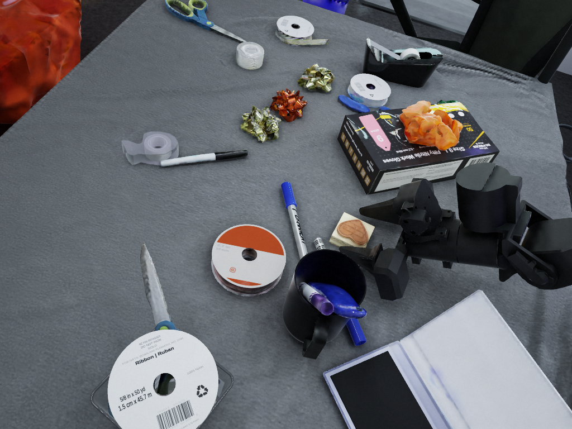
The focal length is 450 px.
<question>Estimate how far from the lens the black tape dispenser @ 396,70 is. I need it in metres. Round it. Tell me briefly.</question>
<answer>0.92 m, roughly.</answer>
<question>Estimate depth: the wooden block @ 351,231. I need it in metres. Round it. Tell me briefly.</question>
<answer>Around 0.65 m.</answer>
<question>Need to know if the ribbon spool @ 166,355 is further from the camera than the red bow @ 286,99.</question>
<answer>no</answer>
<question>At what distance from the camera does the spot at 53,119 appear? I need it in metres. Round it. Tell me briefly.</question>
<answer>Looks like 0.72 m.</answer>
